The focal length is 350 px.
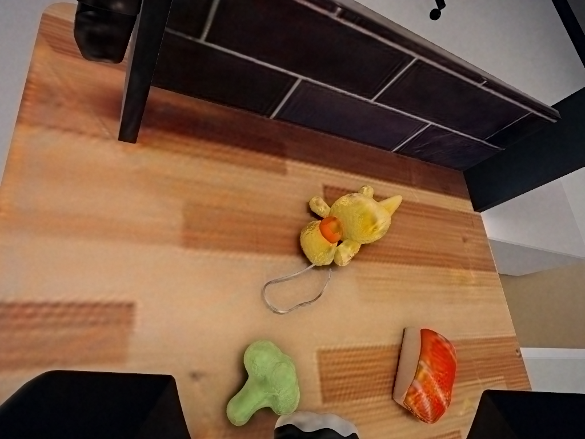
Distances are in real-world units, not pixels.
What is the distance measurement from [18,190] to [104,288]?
6.4 cm

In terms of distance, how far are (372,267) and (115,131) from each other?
19.7cm

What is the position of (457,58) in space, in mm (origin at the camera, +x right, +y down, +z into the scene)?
(113, -110, 240)

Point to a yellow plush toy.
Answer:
(367,214)

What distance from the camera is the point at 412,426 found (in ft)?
0.769

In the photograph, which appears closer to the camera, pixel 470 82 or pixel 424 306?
pixel 470 82

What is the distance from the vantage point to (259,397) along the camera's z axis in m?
0.176

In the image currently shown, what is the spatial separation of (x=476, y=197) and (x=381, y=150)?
12.2 centimetres

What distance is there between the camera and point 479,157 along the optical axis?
1.160ft

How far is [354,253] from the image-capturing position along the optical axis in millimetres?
237

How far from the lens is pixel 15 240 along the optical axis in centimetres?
16.4

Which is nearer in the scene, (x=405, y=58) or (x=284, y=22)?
(x=284, y=22)

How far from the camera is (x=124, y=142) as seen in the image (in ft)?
0.680

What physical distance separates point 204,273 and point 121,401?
163mm

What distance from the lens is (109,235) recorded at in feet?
0.608

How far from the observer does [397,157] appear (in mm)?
333

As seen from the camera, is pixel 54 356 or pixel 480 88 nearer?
pixel 54 356

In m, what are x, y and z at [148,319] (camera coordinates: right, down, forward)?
(-0.074, 0.051, 0.180)

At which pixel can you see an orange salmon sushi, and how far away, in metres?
[436,356], 0.229 metres

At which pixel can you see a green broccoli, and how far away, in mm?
[279, 379], 173 mm
